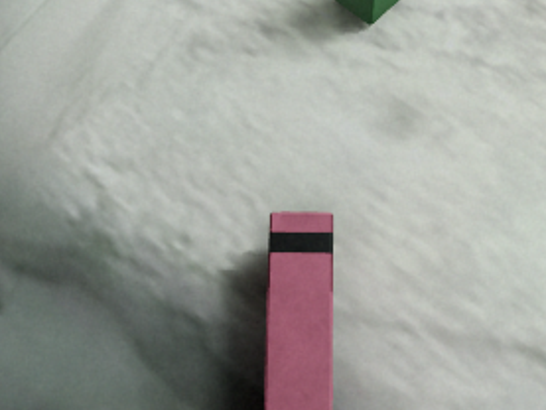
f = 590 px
Q: Distance of the spot at pixel <454, 273> from the lens?
A: 7.4in
Q: How much distance separates the camera from the spot at pixel <198, 180>?
A: 8.1in
Q: please estimate depth for the spot at pixel <146, 381>
A: 7.4in
Q: The spot at pixel <38, 239>: less than 10in from camera?
A: yep
Q: Compute the depth of the spot at pixel <18, 375> in camera coordinates.
A: 7.5in
Q: I want to know how far the spot at pixel <446, 282> is from the camera.
A: 7.4in
Q: Camera-to-spot at pixel <245, 269> range?
A: 7.7in
